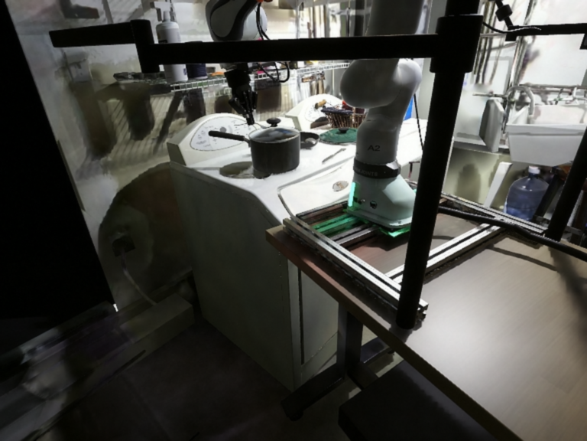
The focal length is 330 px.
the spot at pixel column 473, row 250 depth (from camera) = 0.801 m.
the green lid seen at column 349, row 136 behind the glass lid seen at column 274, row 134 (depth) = 0.376 m.
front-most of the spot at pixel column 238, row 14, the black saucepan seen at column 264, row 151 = The spot at pixel column 238, row 14.
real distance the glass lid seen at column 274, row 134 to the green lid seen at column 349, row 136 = 0.509 m.
